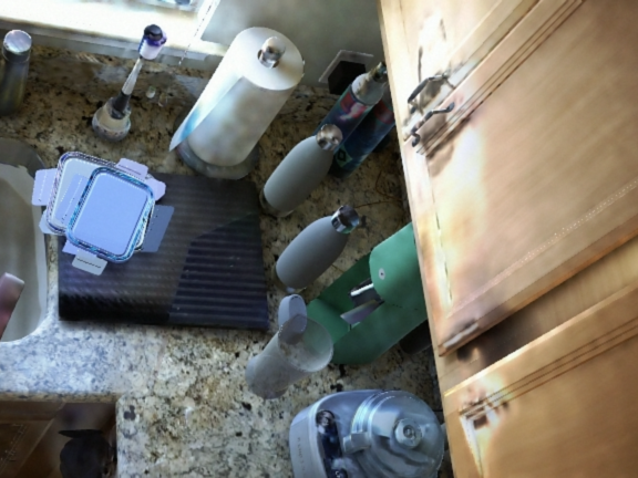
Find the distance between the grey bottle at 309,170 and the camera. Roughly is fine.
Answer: 1.9 metres
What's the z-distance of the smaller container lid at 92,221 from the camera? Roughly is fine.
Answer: 1.8 metres
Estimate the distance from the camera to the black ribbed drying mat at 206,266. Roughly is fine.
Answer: 1.9 metres
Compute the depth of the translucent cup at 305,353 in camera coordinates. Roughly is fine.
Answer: 1.8 metres
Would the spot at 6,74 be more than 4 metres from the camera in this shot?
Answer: no
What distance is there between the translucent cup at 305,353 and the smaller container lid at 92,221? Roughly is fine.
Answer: 0.5 metres
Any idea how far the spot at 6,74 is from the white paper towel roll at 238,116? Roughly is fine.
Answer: 0.4 metres
